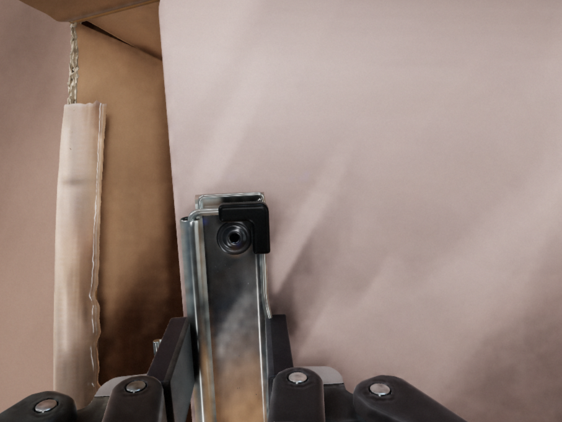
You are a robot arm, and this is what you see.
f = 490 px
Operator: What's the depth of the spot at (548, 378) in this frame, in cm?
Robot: The spot at (548, 378) has a depth from the camera of 17.1cm.
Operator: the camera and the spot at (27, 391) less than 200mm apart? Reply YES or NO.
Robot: NO
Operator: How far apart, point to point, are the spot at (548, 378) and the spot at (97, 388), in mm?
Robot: The straight-line distance between the spot at (548, 378) and the spot at (97, 388) is 153mm.
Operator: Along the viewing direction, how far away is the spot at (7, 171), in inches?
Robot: Along the camera's viewing axis, the spot at (7, 171) is 18.0in out.
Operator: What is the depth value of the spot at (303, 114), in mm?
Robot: The distance from the camera to the spot at (303, 114) is 146mm.
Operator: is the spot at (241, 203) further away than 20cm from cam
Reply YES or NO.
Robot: NO
